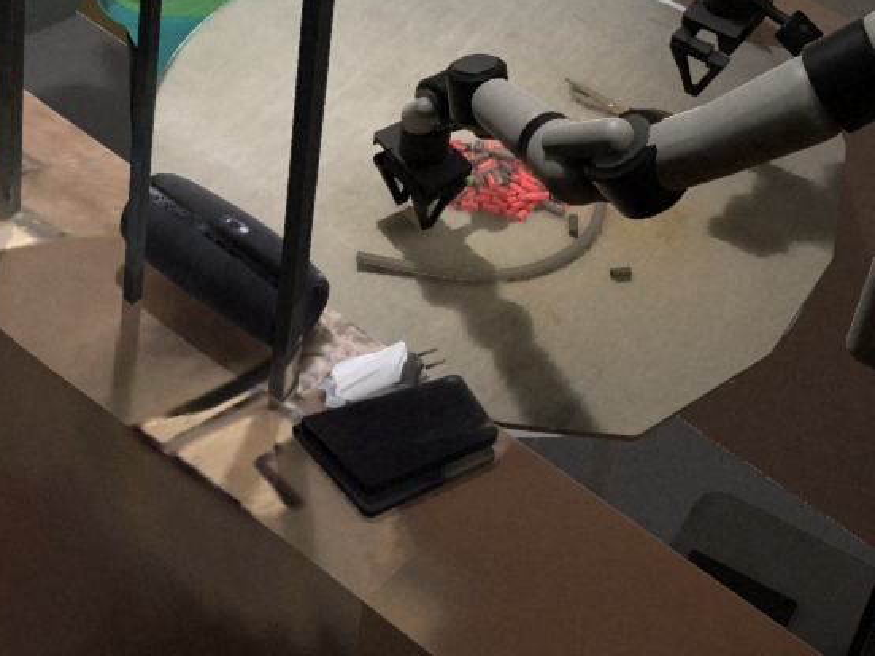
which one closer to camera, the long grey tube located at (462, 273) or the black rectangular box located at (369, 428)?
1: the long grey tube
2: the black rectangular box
2
